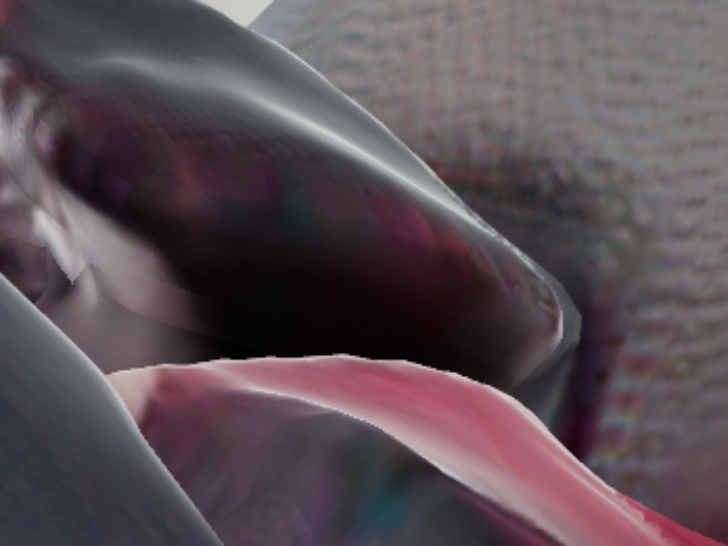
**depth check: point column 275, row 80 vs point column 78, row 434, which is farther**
Point column 275, row 80

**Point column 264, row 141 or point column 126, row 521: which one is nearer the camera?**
Point column 126, row 521

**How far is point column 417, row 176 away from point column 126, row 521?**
20.7 cm

